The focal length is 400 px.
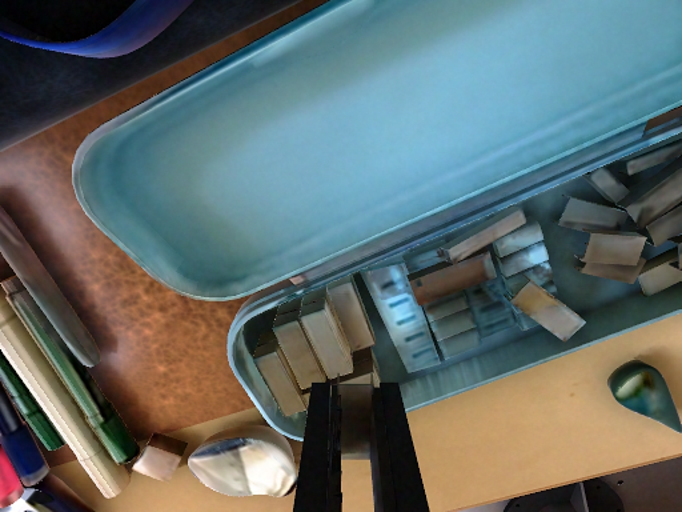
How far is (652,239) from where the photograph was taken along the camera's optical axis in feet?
0.540

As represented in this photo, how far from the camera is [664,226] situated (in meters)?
0.162

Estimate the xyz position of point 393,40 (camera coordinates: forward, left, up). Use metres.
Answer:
(0.117, -0.015, 0.063)

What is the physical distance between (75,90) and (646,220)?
0.642 ft

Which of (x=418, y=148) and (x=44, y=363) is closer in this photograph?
(x=418, y=148)

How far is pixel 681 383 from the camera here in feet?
0.660

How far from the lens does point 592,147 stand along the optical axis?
139 millimetres

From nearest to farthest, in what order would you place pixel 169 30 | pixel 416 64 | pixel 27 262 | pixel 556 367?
pixel 169 30 → pixel 416 64 → pixel 27 262 → pixel 556 367

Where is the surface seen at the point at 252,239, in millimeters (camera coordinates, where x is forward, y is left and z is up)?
(153, 34, 6)

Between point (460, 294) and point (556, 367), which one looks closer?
point (460, 294)

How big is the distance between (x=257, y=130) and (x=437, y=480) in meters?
0.207

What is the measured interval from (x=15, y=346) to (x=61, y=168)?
8.1 cm

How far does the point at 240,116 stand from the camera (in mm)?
124

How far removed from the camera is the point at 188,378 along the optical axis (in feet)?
0.651

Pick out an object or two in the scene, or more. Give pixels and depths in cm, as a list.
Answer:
- tan staple strip (524, 300): 16.4 cm

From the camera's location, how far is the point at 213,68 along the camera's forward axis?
0.341 ft

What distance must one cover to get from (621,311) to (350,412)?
12.7 centimetres

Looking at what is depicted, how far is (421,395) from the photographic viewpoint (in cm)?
18.3
